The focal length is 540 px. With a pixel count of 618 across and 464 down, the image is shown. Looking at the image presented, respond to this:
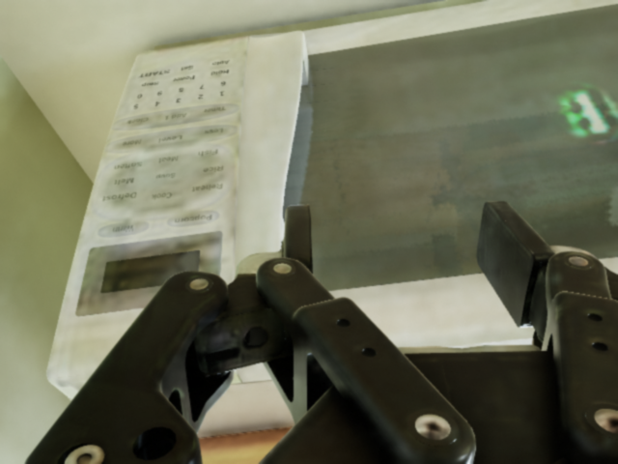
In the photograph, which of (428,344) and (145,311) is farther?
(428,344)

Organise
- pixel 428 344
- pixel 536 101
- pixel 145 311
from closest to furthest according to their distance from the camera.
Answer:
pixel 145 311
pixel 428 344
pixel 536 101

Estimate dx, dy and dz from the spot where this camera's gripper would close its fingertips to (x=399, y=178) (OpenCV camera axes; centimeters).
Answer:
(2.4, -2.9, 13.1)

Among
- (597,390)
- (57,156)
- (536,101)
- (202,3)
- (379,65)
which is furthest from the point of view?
(57,156)

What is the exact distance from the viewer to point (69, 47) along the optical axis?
457 mm

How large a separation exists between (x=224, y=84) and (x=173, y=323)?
0.30m

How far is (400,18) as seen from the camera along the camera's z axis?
0.41 meters

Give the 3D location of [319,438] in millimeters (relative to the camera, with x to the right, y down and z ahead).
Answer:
(2, 31, 82)

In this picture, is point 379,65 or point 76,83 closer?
point 379,65

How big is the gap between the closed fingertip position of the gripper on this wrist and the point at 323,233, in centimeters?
11.9

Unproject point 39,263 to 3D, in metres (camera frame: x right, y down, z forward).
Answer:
(-0.232, 0.027, 0.465)

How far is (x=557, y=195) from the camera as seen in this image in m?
0.28

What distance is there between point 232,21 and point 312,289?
38.2 cm

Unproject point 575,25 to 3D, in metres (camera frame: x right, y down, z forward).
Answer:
(0.182, -0.140, 0.368)

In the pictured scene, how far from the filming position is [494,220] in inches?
6.26

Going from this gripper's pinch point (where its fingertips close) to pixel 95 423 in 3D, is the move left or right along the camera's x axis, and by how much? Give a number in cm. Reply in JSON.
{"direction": "left", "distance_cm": 5.9}

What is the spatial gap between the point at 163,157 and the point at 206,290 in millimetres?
238

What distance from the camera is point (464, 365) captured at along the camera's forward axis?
0.320 ft

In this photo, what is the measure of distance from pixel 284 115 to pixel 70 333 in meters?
0.17

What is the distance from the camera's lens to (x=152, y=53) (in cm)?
42.9

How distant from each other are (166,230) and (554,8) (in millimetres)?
315

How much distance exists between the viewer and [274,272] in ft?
0.40

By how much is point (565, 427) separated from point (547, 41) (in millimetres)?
346

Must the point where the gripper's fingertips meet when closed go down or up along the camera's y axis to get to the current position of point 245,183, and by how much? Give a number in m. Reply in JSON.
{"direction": "up", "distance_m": 0.026}

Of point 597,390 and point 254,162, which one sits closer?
point 597,390

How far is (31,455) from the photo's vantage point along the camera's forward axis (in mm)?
77

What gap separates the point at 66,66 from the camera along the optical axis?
1.542 ft
